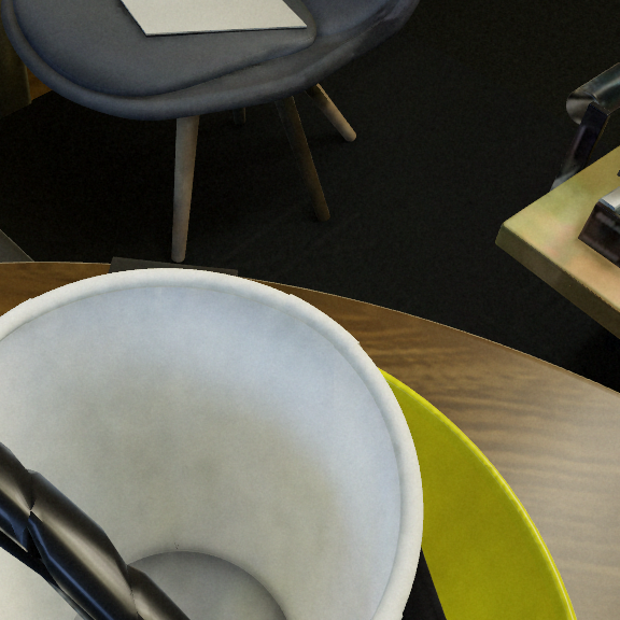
Which of the spot at 273,540 and the spot at 353,330 is closer to the fingertips? Tell me briefly.
I'd say the spot at 273,540.
